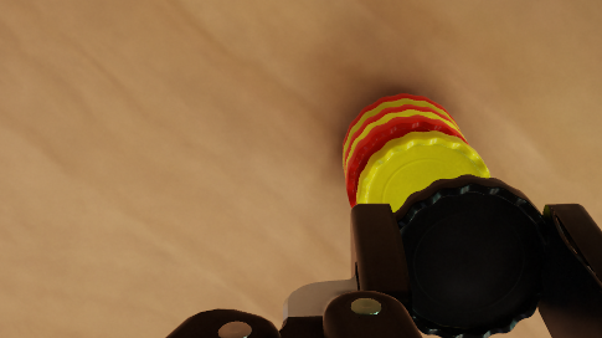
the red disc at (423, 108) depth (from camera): 9 inches.
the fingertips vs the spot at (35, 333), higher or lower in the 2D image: Higher.
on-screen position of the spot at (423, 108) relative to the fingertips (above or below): Above.
